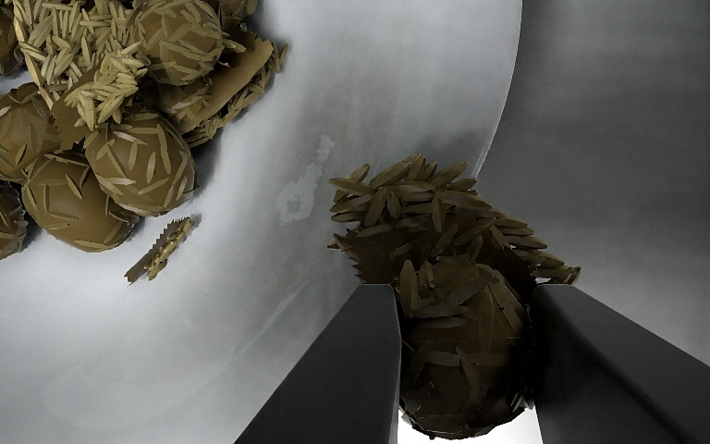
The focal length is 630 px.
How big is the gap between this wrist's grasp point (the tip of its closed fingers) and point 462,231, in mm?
13

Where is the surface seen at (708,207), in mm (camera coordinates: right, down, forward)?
(81, -3, 143)

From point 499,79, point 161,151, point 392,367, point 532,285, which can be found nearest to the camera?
point 392,367

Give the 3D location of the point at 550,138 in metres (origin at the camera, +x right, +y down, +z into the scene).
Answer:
(0.046, -0.020, 0.148)

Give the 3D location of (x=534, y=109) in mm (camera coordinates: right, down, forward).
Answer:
(43, -27, 149)

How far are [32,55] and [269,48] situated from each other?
0.166ft

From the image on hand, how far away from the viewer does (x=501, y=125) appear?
0.493ft

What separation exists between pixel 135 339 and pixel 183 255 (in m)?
0.023

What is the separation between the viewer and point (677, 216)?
14.4cm

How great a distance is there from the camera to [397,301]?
73mm

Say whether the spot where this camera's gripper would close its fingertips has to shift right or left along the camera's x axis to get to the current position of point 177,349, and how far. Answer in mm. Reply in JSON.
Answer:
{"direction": "left", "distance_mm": 50}

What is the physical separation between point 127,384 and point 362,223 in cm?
8.5

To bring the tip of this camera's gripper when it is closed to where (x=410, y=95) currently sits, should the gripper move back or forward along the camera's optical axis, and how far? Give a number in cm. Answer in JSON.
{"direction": "forward", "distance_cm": 4.5}

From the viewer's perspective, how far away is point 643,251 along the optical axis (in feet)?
0.477

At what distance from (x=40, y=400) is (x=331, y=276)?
0.081 m

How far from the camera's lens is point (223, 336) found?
0.132 m

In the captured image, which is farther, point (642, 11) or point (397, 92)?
point (642, 11)

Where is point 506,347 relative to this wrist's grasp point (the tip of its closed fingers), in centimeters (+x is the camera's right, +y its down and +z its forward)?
(0.5, 0.2, -0.7)

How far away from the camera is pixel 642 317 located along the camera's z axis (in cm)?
14.6

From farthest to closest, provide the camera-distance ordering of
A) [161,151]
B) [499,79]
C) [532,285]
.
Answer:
1. [161,151]
2. [499,79]
3. [532,285]

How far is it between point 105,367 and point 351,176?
0.099 m

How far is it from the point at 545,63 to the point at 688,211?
4.7 centimetres

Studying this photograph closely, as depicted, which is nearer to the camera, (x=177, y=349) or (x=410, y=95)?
(x=410, y=95)

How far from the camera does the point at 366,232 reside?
8.3 centimetres

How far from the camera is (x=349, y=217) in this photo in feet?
0.272

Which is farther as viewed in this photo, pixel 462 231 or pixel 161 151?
pixel 161 151

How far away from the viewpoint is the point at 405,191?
79mm
